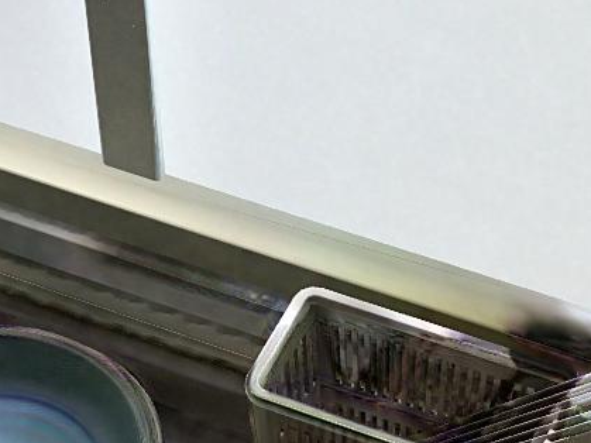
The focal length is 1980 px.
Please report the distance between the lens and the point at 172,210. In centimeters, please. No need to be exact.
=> about 118 cm
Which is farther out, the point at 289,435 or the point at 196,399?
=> the point at 196,399
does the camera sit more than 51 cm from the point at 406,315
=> yep
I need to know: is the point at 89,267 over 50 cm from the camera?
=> yep
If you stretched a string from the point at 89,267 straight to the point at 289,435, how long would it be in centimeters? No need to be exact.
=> about 21 cm
